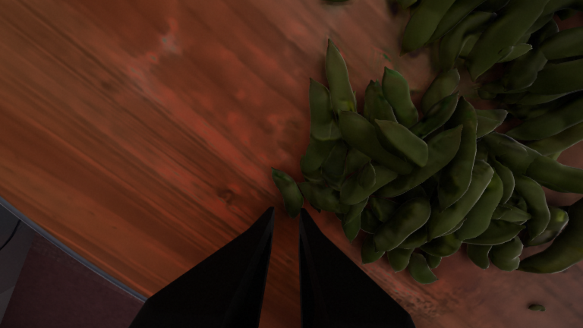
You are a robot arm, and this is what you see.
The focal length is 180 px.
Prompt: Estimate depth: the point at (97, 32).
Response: approx. 0.101 m

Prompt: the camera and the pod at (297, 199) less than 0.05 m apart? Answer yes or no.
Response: no

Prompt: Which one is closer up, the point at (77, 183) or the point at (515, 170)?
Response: the point at (515, 170)

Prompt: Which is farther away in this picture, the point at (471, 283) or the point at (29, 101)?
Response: the point at (471, 283)

